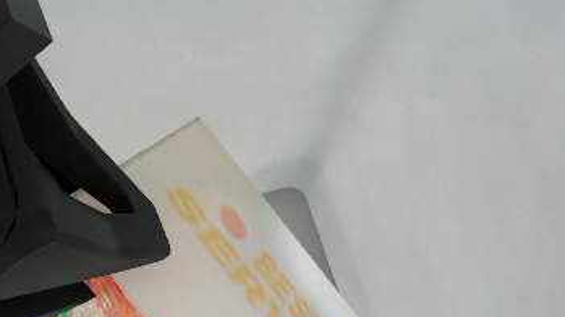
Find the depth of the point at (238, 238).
242 mm.
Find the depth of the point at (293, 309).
244 mm.
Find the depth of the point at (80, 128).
184 mm.
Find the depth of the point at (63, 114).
176 mm.
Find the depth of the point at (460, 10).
235 mm.
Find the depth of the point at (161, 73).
275 mm.
